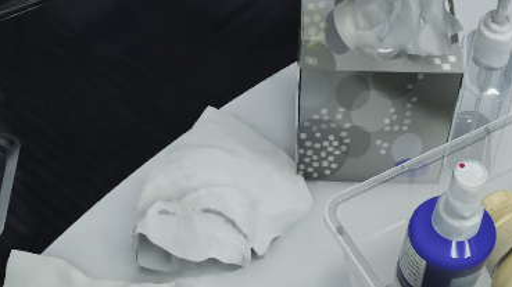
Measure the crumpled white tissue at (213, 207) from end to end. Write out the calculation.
Real size ≈ 13.7 cm
Edges: (157, 270), (271, 144)
Size in pixels = sqrt((271 - 157)^2 + (270 - 144)^2) = 170 px
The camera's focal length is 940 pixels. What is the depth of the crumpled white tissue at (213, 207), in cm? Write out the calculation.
Distance from the camera = focal length * real size / size in pixels = 940 * 13.7 / 170 = 75.8 cm
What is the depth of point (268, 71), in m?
1.827
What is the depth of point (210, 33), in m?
1.889
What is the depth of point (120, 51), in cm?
185.1
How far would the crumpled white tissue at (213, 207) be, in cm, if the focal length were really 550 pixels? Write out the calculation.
Distance from the camera = focal length * real size / size in pixels = 550 * 13.7 / 170 = 44.3 cm
